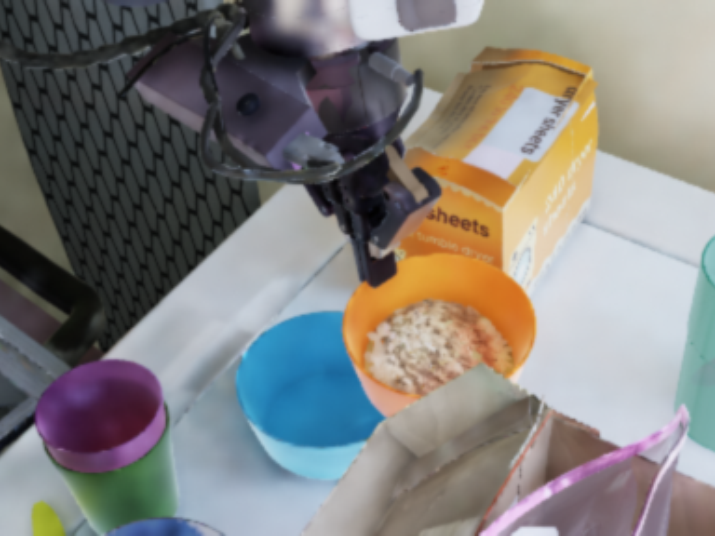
Distance, the green cup at pixel <112, 499> to the purple cup at pixel <73, 419>?
2.5 inches.
Give me the depth of the green cup at pixel <112, 499>.
30.2 inches.
From the camera's point of view, is pixel <604, 2> more than 17 inches away? (yes/no)
Yes.
Estimate the distance between the camera and pixel <272, 36>.
26.4 inches.
